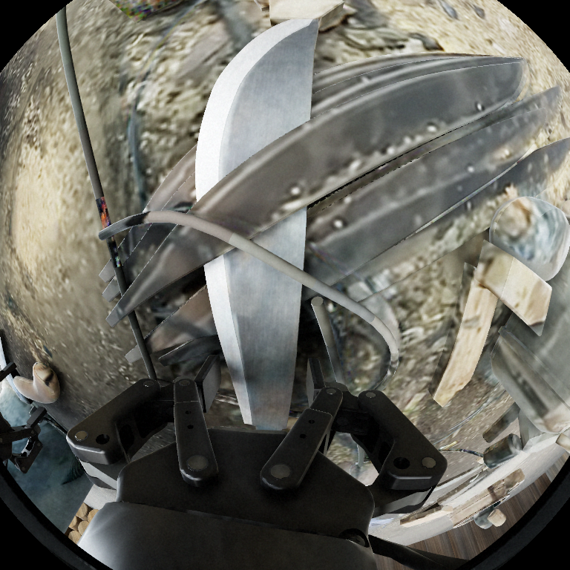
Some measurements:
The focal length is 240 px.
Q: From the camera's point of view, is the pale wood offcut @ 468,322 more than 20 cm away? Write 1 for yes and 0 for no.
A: 0
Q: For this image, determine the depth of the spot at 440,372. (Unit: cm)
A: 16.7 cm
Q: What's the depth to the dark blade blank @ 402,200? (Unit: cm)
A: 11.7 cm
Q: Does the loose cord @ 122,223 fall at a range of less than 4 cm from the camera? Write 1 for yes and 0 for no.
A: 0
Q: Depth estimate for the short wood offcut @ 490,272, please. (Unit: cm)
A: 10.4 cm
